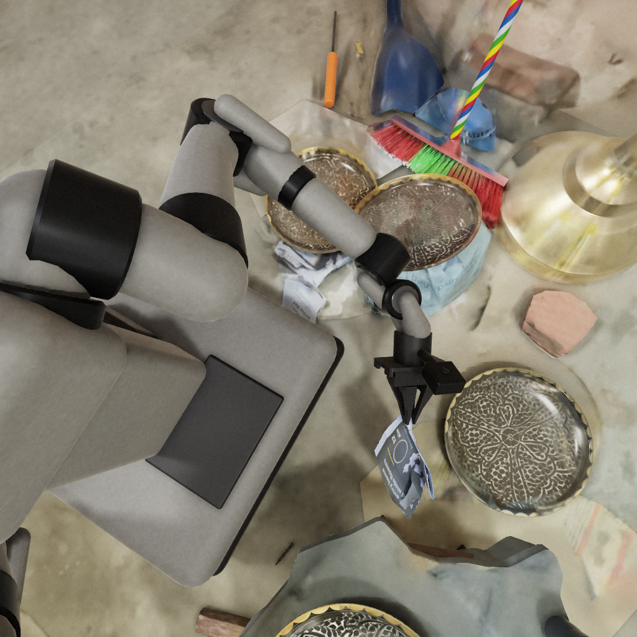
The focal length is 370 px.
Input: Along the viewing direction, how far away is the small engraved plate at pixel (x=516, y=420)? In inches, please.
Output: 30.4 inches
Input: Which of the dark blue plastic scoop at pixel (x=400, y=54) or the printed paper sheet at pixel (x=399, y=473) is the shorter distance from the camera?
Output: the printed paper sheet
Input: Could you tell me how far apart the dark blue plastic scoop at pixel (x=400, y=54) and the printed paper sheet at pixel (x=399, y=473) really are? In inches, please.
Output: 38.7 inches
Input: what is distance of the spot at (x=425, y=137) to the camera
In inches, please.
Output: 33.0 inches
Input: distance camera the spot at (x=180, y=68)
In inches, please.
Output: 39.9 inches
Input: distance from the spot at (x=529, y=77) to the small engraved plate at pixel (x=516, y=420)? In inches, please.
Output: 31.5 inches
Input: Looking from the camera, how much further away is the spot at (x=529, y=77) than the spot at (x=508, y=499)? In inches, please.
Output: 6.3 inches
